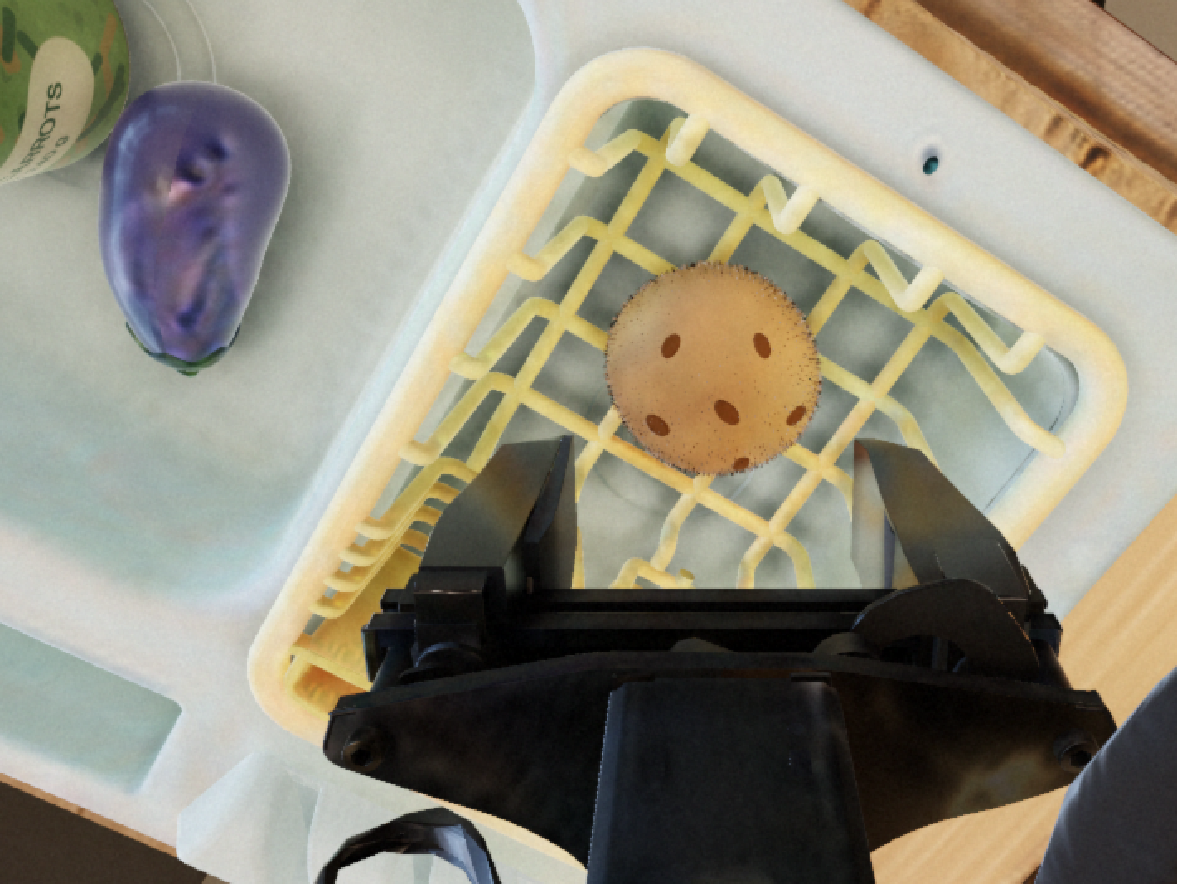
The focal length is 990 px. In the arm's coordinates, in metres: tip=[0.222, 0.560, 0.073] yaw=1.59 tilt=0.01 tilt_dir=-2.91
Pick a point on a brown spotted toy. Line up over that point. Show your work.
Brown spotted toy: at (745, 350)
Going straight down, the gripper lands at: (712, 400)
Error right in the picture ≈ 0.007 m
Error up in the picture ≈ 0.012 m
Picture right, in the arm's axes = (cos(yaw), sin(yaw)) = (cos(1.59), sin(1.59)) = (-0.019, 1.000)
Picture up, in the arm's axes = (-sin(yaw), cos(yaw)) = (-1.000, -0.019)
Move = error right × picture right + error up × picture up = 0.007 × (-0.019, 1.000) + 0.012 × (-1.000, -0.019) = (-0.012, 0.007) m
New position = tip + move = (0.222, 0.560) + (-0.012, 0.007) = (0.210, 0.567) m
Length of the move = √((-0.012)² + 0.007²) = 0.014 m
Lined up before moving (within 0.02 m)? 0.014 < 0.02, so yes
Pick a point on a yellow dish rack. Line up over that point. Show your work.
Yellow dish rack: at (529, 191)
Going straight down, the gripper lands at: (712, 400)
Error right in the picture ≈ -0.035 m
Error up in the picture ≈ 0.054 m
Picture right, in the arm's axes = (cos(yaw), sin(yaw)) = (cos(1.59), sin(1.59)) = (-0.019, 1.000)
Picture up, in the arm's axes = (-sin(yaw), cos(yaw)) = (-1.000, -0.019)
Move = error right × picture right + error up × picture up = -0.035 × (-0.019, 1.000) + 0.054 × (-1.000, -0.019) = (-0.053, -0.036) m
New position = tip + move = (0.222, 0.560) + (-0.053, -0.036) = (0.169, 0.524) m
Length of the move = √((-0.053)² + (-0.036)²) = 0.064 m
Lined up before moving (within 0.02 m)? 0.064 ≥ 0.02, so no
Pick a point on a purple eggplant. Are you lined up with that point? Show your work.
Purple eggplant: at (198, 234)
Going straight down, the gripper lands at: (712, 400)
Error right in the picture ≈ -0.115 m
Error up in the picture ≈ 0.038 m
Picture right, in the arm's axes = (cos(yaw), sin(yaw)) = (cos(1.59), sin(1.59)) = (-0.019, 1.000)
Picture up, in the arm's axes = (-sin(yaw), cos(yaw)) = (-1.000, -0.019)
Move = error right × picture right + error up × picture up = -0.115 × (-0.019, 1.000) + 0.038 × (-1.000, -0.019) = (-0.036, -0.116) m
New position = tip + move = (0.222, 0.560) + (-0.036, -0.116) = (0.186, 0.444) m
Length of the move = √((-0.036)² + (-0.116)²) = 0.121 m
Lined up (within 0.02 m)? 0.121 ≥ 0.02, so no
